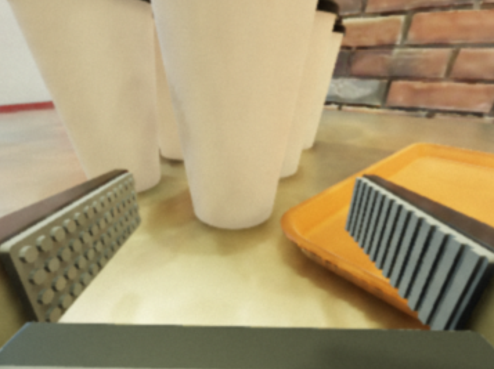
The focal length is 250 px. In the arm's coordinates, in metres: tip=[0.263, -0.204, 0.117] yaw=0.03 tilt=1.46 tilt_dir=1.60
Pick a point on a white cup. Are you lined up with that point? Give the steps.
White cup: pixel (215, 75)
Where the gripper would land if lowered vertically: (241, 270)
Gap right in the picture ≈ -0.014 m
Gap up in the picture ≈ 0.031 m
Picture right, in the arm's axes = (cos(yaw), sin(yaw)) = (cos(0.03), sin(0.03)) = (1.000, 0.030)
Picture up, in the arm's axes = (-sin(yaw), cos(yaw)) = (-0.030, 1.000)
Move = gap right * picture right + gap up * picture up = -0.014 * (1.000, 0.030) + 0.031 * (-0.030, 1.000) = (-0.015, 0.031) m
Target = tip + move = (0.263, -0.204) + (-0.015, 0.031) = (0.248, -0.173) m
Distance to move = sqrt((-0.015)^2 + 0.031^2) = 0.034 m
Lined up (within 0.02 m)? 0.034 >= 0.02, so no
